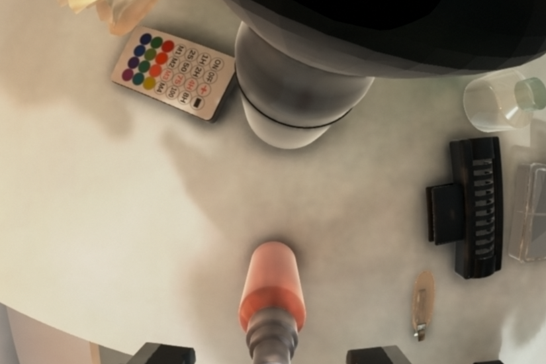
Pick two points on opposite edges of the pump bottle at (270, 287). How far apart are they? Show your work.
Real size: about 2.6 cm
Edges: (244, 287), (301, 287)
Size in the image = 301 - 244 = 57 px
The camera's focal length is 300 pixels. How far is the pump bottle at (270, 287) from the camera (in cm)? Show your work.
Distance = focal length * real size / size in the image = 300 * 2.6 / 57 = 13.7 cm
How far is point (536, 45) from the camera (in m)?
0.012
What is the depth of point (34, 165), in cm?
19.6
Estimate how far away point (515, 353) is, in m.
0.204
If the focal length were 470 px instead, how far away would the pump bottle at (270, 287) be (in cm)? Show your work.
Distance = focal length * real size / size in the image = 470 * 2.6 / 57 = 21.4 cm
